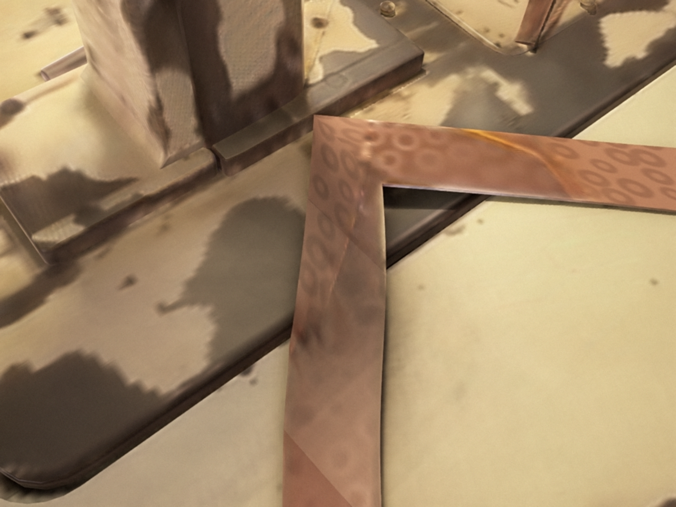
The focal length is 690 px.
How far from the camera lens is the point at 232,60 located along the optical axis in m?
0.20

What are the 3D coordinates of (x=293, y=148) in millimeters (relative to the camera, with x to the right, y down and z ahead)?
(-15, -35, 230)

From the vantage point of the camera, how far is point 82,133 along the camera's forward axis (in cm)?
21.8

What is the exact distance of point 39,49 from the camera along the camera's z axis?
248 mm

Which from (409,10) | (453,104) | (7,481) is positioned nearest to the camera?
(7,481)

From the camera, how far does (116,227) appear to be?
20.7cm

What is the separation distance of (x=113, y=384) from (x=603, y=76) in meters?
0.20

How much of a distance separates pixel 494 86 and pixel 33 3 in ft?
0.58

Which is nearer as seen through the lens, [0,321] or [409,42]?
[0,321]

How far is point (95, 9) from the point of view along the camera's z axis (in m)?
0.19

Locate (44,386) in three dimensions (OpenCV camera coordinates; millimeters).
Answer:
(-78, 35, 182)

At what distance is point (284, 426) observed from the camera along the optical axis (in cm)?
17.2

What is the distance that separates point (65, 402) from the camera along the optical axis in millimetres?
180

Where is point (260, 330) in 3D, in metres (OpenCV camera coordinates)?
(-0.022, 0.022, 0.194)

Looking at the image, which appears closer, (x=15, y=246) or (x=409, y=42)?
(x=15, y=246)

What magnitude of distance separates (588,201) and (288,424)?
0.12 m

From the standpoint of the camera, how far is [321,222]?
0.20 m

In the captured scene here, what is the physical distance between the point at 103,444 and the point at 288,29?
0.13m

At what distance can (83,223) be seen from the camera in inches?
7.88

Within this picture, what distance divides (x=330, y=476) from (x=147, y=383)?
5.7cm

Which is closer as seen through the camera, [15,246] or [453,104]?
[15,246]

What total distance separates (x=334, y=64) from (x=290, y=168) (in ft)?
0.15

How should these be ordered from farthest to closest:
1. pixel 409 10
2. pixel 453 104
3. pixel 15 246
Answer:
pixel 409 10 → pixel 453 104 → pixel 15 246
